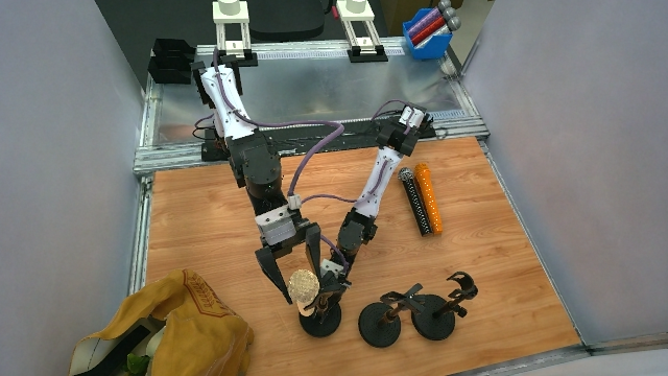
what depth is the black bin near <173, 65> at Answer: 49.2 inches.
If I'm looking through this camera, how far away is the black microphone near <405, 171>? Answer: 41.9 inches.
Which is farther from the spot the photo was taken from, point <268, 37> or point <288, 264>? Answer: Point <268, 37>.
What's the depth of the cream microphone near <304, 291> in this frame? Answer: 19.7 inches.
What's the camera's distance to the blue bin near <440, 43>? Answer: 54.0 inches.
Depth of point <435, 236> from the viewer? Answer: 39.9 inches.
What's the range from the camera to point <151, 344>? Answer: 27.9 inches.
